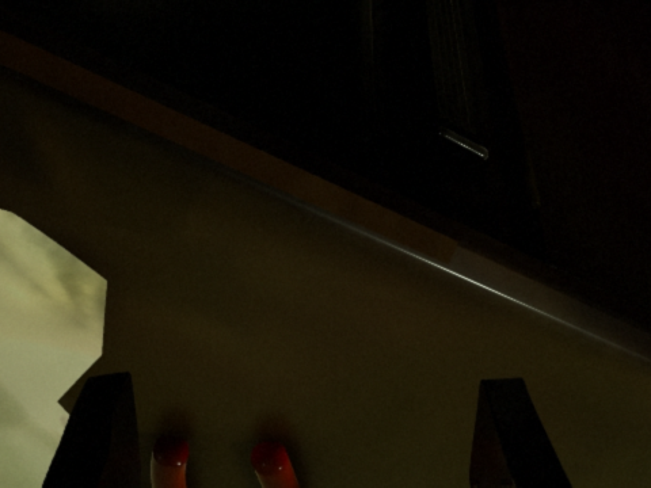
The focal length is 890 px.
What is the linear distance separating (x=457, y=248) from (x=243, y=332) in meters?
0.059

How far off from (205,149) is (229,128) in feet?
0.036

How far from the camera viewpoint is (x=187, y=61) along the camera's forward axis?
314 millimetres

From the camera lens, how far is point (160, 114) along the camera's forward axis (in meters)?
0.181

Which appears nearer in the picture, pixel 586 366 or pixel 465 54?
pixel 586 366

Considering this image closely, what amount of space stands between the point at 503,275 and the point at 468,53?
0.111m

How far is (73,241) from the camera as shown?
8.03 inches

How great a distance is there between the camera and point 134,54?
31.2cm

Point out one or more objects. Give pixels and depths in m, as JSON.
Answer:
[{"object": "red handled pliers", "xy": [168, 475], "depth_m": 0.266}]

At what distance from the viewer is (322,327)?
227 mm

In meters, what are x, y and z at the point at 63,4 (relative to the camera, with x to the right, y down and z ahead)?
(-0.088, -0.081, 0.297)

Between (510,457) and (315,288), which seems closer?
(510,457)

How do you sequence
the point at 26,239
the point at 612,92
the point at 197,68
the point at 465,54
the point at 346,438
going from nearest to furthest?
the point at 26,239, the point at 346,438, the point at 465,54, the point at 197,68, the point at 612,92

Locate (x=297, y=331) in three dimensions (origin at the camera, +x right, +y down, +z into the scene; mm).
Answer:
(-7, 22, 228)

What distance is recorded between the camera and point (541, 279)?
0.733ft

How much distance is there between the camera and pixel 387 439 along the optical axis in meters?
0.268

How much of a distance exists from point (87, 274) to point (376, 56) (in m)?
0.113

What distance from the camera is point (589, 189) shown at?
293mm
